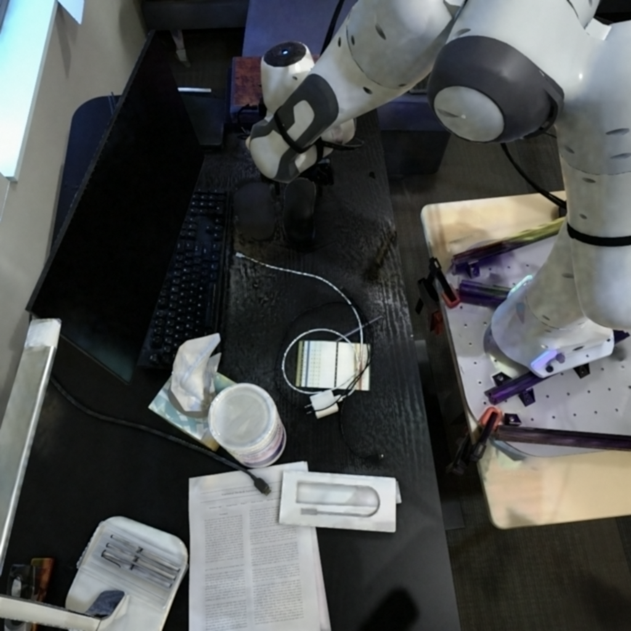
- the white open box located at <301, 506> maximum length: 0.20 meters
- width of the white wipes canister located at <258, 422> in scene: 0.10 meters
- distant one of the striped printed card located at <335, 357>, the black monitor located at <150, 150>: The striped printed card
